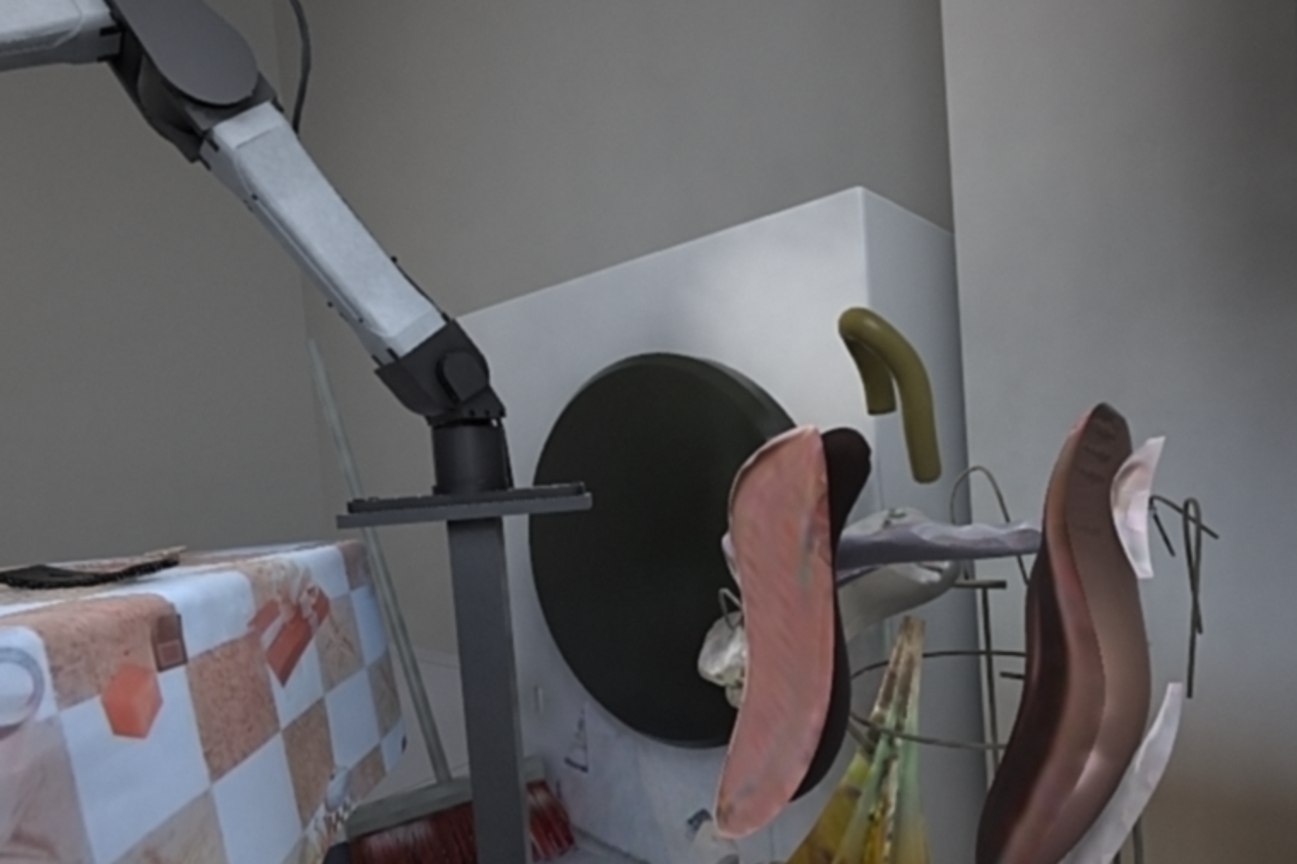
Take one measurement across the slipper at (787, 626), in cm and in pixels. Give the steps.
Physical size ≈ 20.2 cm
Opposite edges: (771, 817), (804, 426)
Size in the image = √((804 - 771)² + (817 - 426)²) = 392 px
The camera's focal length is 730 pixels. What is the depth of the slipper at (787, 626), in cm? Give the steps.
Depth = focal length · physical size / size in the image = 730 · 20.2 / 392 = 37.6 cm
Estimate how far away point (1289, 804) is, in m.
0.760
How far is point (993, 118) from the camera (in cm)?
88.1
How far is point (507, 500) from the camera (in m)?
0.643
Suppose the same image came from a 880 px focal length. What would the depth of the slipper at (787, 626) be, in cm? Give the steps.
Depth = focal length · physical size / size in the image = 880 · 20.2 / 392 = 45.3 cm
